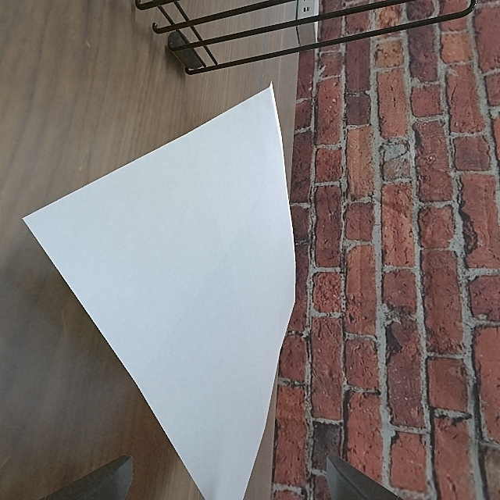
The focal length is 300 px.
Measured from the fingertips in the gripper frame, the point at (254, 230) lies 0.4 in to the right, 3.8 in up and 2.5 in forward.
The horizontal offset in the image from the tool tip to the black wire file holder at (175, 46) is 2.0 in to the left.
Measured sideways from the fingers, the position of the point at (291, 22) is 1.4 in to the right.
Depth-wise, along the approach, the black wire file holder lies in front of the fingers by 5.0 in.
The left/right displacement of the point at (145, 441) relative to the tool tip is 2.6 in to the left.
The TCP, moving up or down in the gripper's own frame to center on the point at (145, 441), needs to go 2.2 in down.
